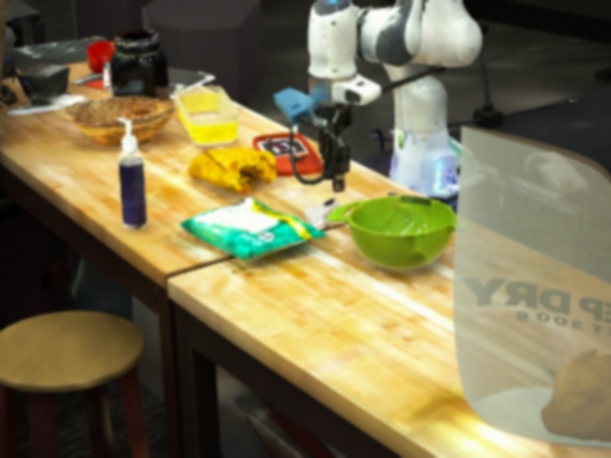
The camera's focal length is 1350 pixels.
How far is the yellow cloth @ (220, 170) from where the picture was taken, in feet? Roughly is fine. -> 9
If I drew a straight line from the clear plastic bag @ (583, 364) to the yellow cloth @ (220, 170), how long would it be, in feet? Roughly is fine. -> 4
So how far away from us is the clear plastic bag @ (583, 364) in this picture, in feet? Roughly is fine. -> 6
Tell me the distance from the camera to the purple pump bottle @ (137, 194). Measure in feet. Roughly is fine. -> 8
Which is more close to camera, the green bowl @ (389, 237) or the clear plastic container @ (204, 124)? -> green bowl
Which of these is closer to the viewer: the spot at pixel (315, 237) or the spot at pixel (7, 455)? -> spot at pixel (315, 237)
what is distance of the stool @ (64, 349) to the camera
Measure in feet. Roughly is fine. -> 9
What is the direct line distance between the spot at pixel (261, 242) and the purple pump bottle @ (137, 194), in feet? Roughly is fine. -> 1
